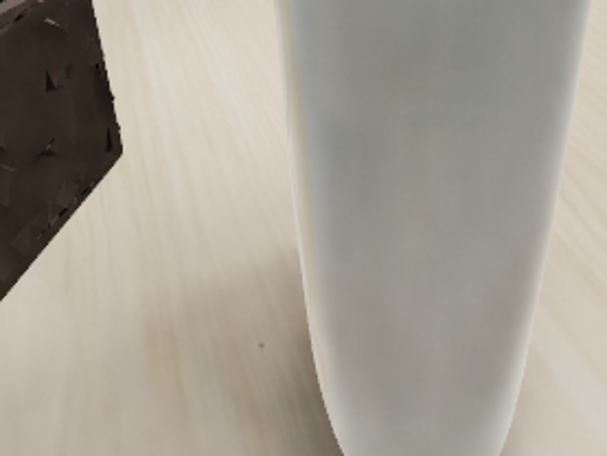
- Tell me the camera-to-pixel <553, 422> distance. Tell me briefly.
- Maybe 0.161 meters.
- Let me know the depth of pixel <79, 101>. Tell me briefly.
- It's 0.078 meters away.
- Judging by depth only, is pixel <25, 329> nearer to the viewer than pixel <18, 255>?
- no
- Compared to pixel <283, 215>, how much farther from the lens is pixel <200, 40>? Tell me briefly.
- The gap is 0.095 meters.
